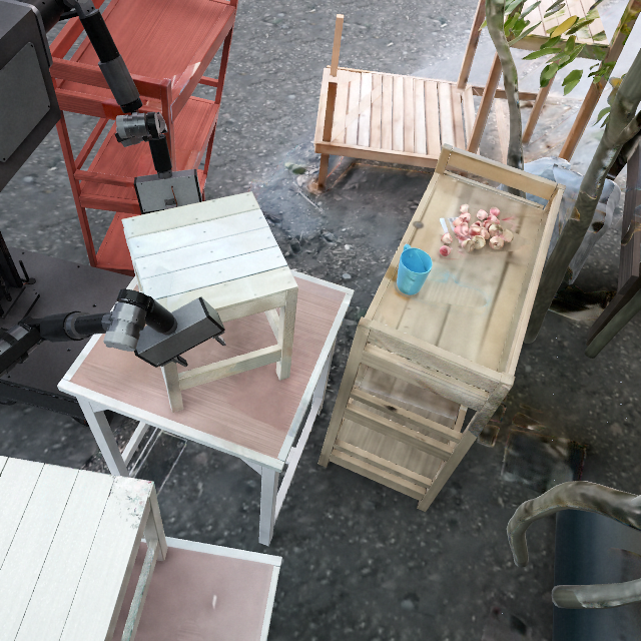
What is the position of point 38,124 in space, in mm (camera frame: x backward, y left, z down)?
(-1520, 672, -466)

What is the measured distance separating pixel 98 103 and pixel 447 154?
3.580 ft

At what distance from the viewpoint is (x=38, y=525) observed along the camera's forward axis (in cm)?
102.5

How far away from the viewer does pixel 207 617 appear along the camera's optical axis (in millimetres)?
1321

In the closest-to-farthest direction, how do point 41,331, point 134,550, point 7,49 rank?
point 134,550
point 41,331
point 7,49

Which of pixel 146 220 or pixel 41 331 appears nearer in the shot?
pixel 41 331

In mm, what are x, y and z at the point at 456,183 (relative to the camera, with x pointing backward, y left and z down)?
(-2095, -446, -449)

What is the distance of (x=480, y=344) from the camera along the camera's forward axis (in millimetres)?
1714

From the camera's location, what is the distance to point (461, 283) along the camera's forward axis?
6.020 ft

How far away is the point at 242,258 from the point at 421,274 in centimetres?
52.7

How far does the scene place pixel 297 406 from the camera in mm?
1636

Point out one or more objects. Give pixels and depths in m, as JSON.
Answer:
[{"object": "slatted wooden furniture", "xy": [330, 122], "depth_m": 2.854}, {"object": "blue mug", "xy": [415, 260], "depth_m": 1.778}, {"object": "wooden shelf rack", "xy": [457, 313], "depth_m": 1.767}]

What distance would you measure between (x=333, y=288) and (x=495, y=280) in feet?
1.551

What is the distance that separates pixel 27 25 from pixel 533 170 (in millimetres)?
1885

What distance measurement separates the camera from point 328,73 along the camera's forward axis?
326.7 centimetres

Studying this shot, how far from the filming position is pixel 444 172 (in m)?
2.117

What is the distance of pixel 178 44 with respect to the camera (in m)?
2.082

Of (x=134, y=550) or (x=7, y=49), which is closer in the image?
(x=134, y=550)
